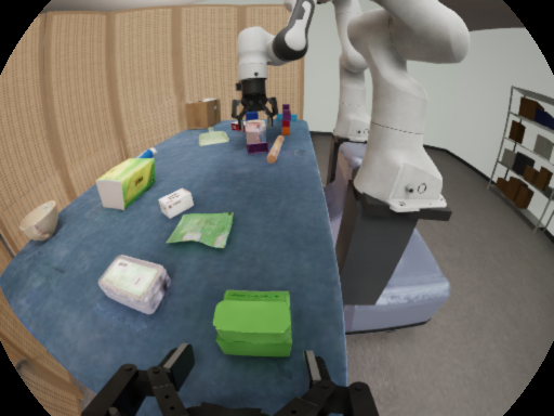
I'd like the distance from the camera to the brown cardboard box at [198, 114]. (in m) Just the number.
1.016

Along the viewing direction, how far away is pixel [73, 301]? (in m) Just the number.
0.182

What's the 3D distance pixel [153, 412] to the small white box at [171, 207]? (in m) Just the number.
0.324

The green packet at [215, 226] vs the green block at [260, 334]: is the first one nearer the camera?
nope

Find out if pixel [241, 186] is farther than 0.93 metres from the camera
nope

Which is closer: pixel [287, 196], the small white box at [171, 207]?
small white box at [171, 207]

